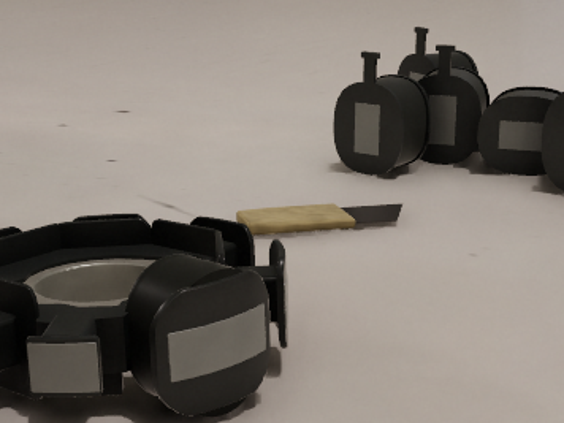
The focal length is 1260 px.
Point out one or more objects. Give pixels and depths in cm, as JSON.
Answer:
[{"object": "black segmented ring", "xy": [16, 331], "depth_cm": 25.8}]

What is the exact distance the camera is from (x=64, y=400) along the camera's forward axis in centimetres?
26.7

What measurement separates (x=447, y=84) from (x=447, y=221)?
0.260 feet

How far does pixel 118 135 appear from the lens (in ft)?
1.721

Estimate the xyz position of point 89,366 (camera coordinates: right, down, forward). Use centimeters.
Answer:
(-3.7, 3.0, 24.3)

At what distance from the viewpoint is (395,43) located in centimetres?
77.8

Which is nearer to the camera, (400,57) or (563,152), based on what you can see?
(563,152)

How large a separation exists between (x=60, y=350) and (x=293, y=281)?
113 mm

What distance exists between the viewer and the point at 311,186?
1.459 feet

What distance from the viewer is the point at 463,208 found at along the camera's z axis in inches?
16.45

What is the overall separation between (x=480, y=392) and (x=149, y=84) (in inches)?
15.61

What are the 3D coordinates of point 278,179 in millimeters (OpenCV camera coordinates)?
(-2, -11, 453)

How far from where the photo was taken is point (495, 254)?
0.370 meters

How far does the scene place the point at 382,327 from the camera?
1.023ft

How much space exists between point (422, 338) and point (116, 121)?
0.279 metres

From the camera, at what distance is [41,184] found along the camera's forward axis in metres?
0.445

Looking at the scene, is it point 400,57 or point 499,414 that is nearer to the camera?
point 499,414
